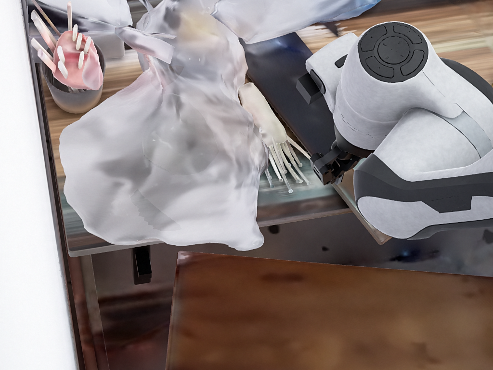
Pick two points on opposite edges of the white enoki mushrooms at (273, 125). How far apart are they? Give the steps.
Real size ≈ 14.1 cm
Edges: (252, 82), (301, 182)
Apparent size = √((301 − 252)² + (182 − 82)²) = 111 px
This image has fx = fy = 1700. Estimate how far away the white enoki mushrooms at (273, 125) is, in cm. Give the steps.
Distance from the camera = focal length × real size / apparent size = 1700 × 14.1 / 111 = 215.9 cm
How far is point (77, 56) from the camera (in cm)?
195.0
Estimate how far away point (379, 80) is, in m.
1.68
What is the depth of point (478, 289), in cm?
233.8
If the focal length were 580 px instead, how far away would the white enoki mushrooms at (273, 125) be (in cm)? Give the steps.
Distance from the camera = focal length × real size / apparent size = 580 × 14.1 / 111 = 73.7 cm
